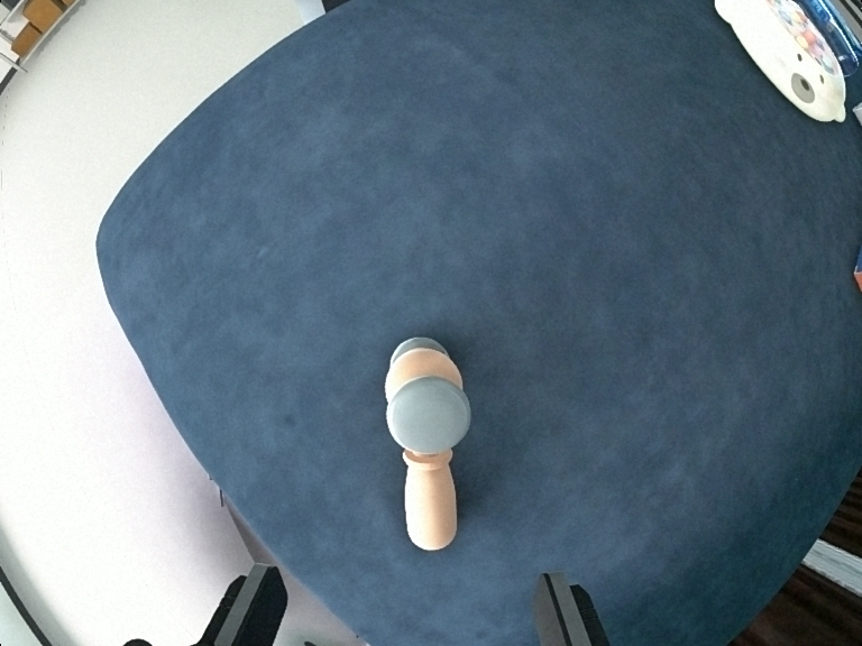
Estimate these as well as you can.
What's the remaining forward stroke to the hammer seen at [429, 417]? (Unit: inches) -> 1.7
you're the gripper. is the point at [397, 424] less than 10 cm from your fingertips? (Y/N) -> Y
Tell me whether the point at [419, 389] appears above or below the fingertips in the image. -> above
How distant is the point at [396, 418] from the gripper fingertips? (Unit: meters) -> 0.061
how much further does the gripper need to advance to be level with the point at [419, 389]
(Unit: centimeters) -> 4.3
